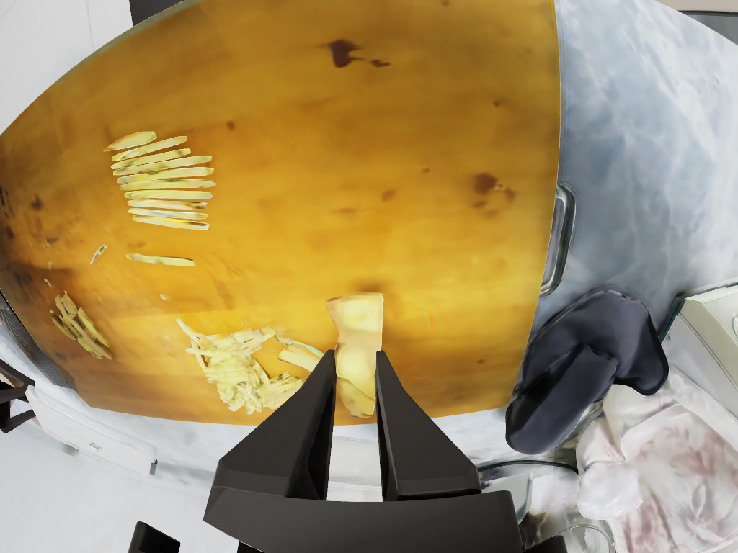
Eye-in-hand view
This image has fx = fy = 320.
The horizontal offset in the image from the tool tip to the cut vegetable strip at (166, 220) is 0.12 m left.
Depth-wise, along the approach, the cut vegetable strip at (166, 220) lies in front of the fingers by 0.06 m.
